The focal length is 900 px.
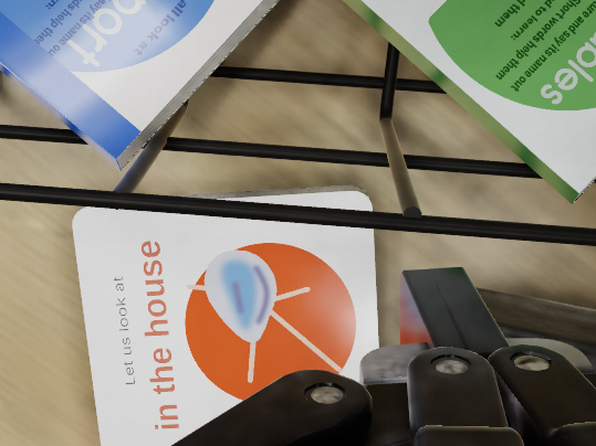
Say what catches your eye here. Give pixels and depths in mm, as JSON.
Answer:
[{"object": "black wire holder", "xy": [159, 142], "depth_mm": 248}]

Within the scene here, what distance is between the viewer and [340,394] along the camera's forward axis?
120mm

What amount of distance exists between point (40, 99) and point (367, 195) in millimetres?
116

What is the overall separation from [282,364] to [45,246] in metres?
0.094

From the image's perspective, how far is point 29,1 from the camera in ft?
0.819

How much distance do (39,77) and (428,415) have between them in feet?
0.561

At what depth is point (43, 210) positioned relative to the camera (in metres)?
0.314

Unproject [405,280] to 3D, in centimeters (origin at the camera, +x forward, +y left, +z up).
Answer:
(16.4, -1.9, -1.1)

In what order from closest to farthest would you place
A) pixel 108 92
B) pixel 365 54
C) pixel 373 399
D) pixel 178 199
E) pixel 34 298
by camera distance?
pixel 373 399, pixel 178 199, pixel 108 92, pixel 365 54, pixel 34 298

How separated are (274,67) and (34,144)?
8.7cm

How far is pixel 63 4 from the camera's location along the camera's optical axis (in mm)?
250

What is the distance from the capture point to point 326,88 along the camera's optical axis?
11.93 inches

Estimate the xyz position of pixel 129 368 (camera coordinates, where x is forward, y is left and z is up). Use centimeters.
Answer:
(31.3, 5.9, -5.1)

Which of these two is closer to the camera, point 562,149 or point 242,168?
point 562,149

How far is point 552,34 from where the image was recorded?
0.832 feet

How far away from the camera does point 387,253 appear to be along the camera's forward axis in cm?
31.7

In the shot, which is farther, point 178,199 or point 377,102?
point 377,102

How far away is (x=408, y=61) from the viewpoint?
0.301 meters
